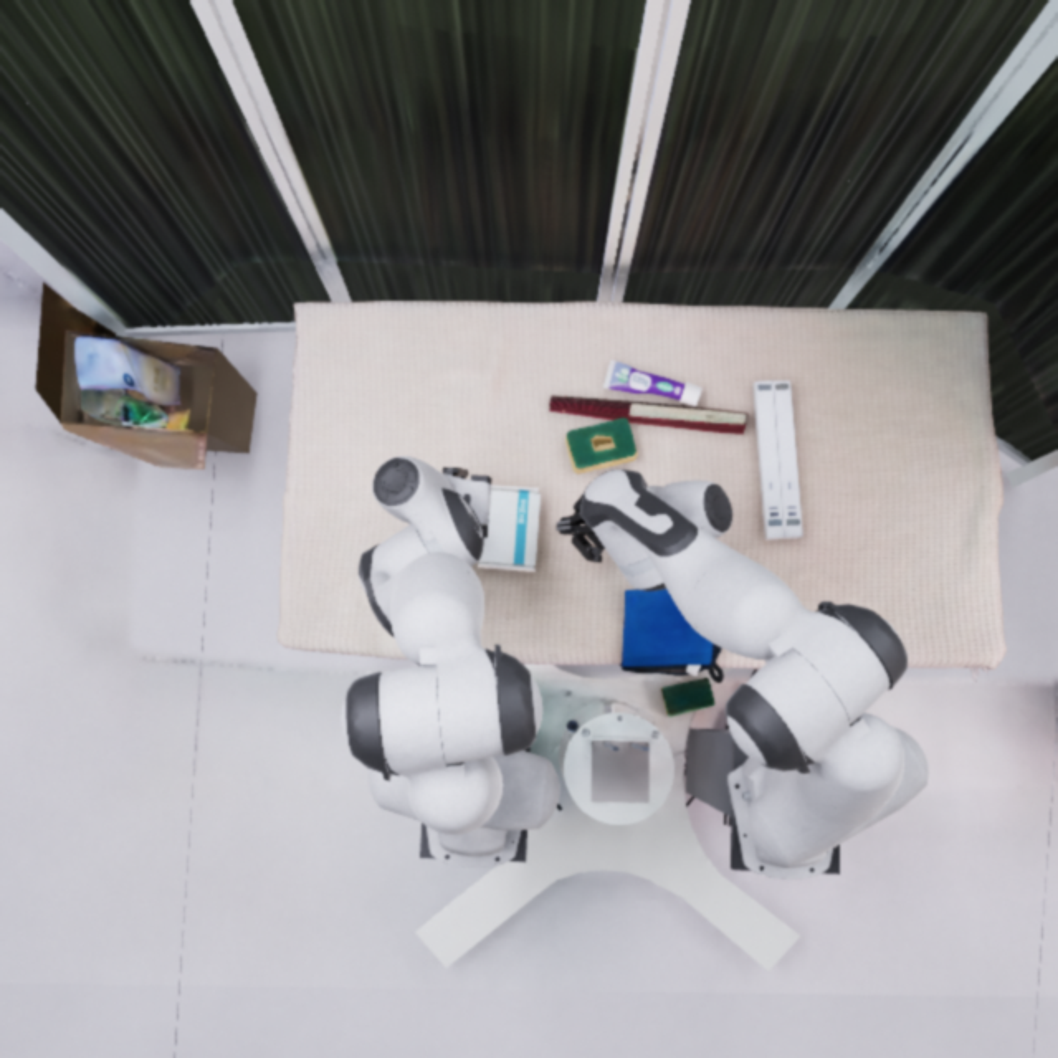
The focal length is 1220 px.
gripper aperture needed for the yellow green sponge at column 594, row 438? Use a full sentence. Edge to edge, the yellow green sponge at column 594, row 438 spans 0.07 m.
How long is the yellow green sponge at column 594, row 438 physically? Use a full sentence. In the real world, the longest dimension of the yellow green sponge at column 594, row 438 is about 0.11 m.
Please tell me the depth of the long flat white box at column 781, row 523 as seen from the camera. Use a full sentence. The depth of the long flat white box at column 781, row 523 is 2.02 m.
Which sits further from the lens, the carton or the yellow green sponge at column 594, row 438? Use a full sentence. Looking at the yellow green sponge at column 594, row 438 and the carton, the one further back is the carton.
